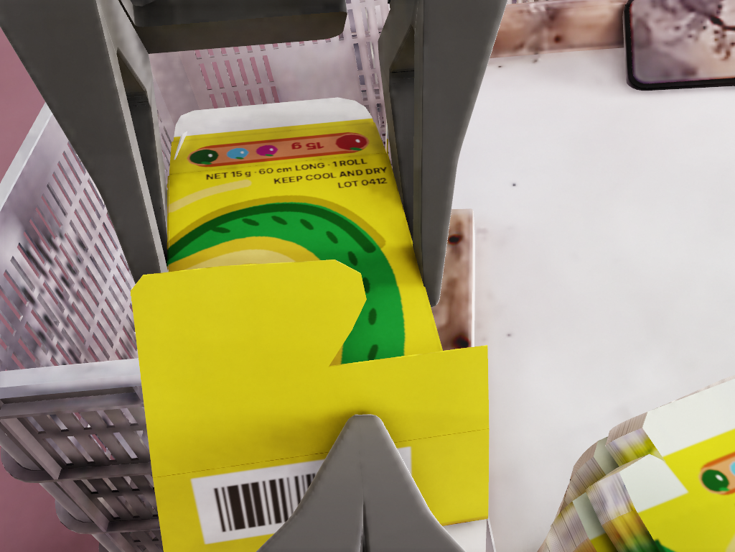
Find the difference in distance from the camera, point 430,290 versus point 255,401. Estimated 52 millimeters.
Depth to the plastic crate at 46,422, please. Around 507 millimeters.
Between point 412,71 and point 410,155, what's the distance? It comes to 23 millimeters.
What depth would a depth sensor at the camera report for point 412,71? 190 millimeters or so.
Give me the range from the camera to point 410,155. It's about 183 millimeters away.
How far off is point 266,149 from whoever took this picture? Maybe 193 millimeters.
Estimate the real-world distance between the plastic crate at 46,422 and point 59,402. Approximately 35 millimeters.
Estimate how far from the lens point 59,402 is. Approximately 483 millimeters.
